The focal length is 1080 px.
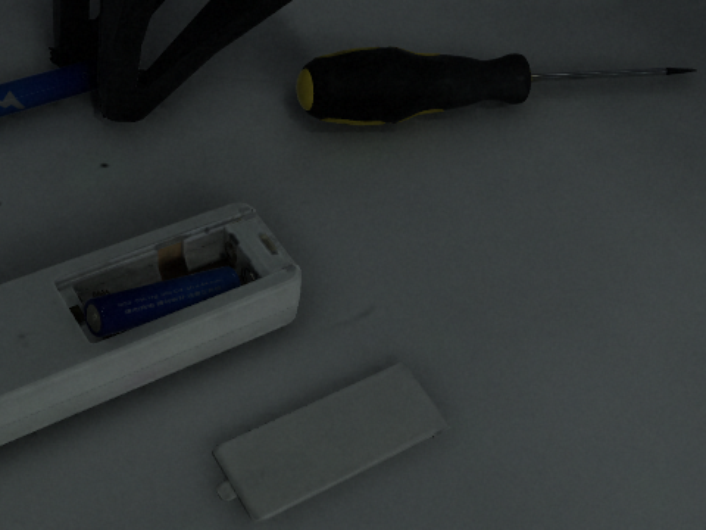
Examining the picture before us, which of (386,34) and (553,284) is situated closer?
(553,284)

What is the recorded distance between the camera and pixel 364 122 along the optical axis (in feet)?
1.195

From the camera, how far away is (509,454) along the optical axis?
298mm

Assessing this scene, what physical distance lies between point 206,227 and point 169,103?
7.7 centimetres

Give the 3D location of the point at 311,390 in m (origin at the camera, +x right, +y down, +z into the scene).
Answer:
(-0.012, 0.035, 0.303)

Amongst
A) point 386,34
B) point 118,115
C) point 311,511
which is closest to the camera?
point 311,511

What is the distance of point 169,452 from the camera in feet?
0.936

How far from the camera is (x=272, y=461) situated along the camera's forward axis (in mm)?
284

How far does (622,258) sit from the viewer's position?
1.152 feet

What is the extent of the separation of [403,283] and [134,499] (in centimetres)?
10.5

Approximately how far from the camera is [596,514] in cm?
29.0

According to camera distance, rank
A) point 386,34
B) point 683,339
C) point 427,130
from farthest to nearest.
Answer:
point 386,34 → point 427,130 → point 683,339

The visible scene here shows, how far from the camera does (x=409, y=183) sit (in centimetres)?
36.0

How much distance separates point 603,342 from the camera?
1.075 ft

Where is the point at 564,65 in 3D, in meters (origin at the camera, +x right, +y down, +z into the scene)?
(0.080, -0.076, 0.411)

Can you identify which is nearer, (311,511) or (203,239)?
(311,511)

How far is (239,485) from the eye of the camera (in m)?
0.278

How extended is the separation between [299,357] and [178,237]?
0.157 ft

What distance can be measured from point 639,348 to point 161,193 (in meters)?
0.156

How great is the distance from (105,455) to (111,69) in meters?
0.122

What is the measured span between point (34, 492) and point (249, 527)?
0.054 meters

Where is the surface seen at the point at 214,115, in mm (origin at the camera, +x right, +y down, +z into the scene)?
(-47, -51, 369)

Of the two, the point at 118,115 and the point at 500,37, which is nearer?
the point at 118,115
